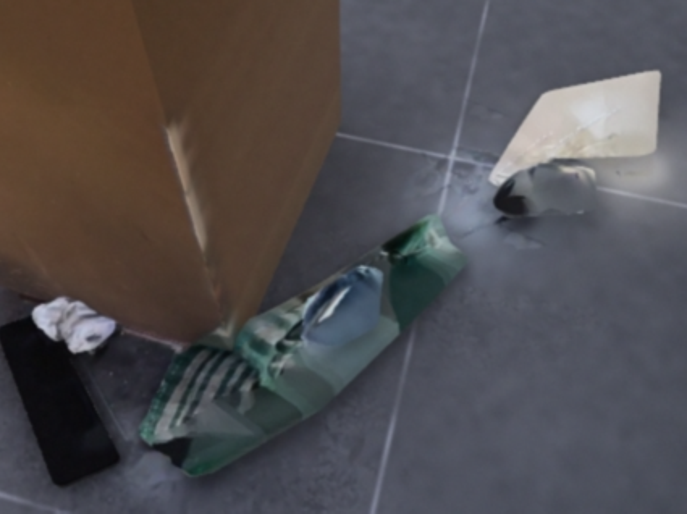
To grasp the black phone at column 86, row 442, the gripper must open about 1.8 in.
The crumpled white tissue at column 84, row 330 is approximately 1.3 in in width.
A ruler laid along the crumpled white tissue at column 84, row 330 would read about 2.2 in.
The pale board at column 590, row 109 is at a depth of 29.0 in.
